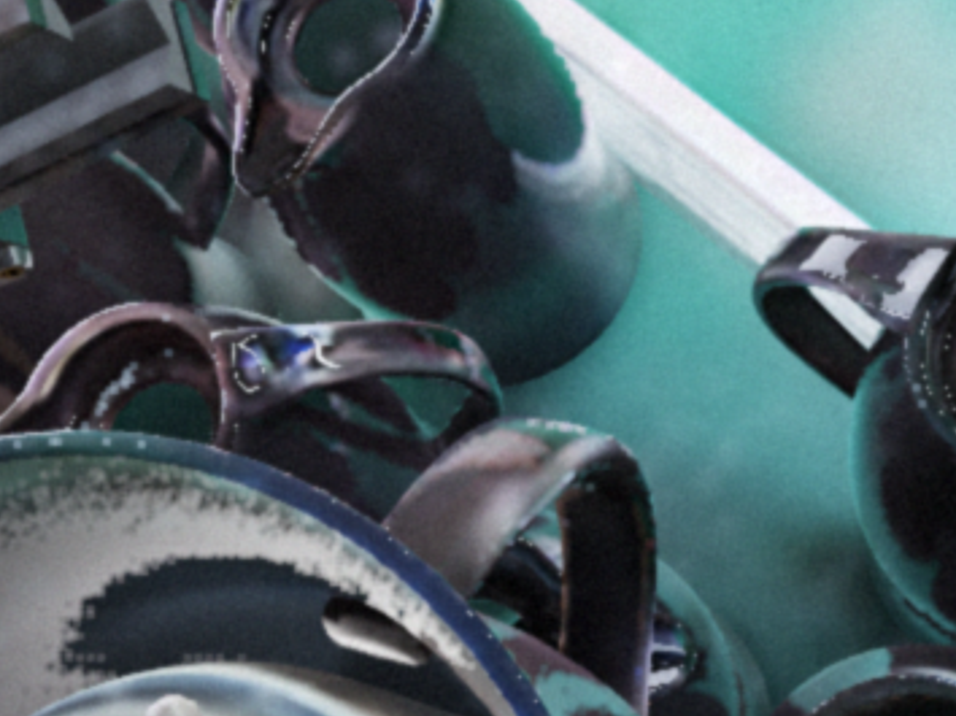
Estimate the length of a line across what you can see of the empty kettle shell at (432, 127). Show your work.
Real span ≈ 11.9 cm
Endpoints: (266, 202), (569, 66)
Span in the image = √((569 − 266)² + (202 − 66)²) = 332 px
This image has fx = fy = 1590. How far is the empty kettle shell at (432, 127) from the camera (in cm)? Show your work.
Depth = focal length × real span / span in the image = 1590 × 11.9 / 332 = 57.0 cm
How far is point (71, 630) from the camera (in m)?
0.212
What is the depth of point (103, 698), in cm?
18.7
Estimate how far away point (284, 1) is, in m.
0.536
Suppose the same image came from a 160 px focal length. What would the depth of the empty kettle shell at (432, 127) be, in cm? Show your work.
Depth = focal length × real span / span in the image = 160 × 11.9 / 332 = 5.7 cm
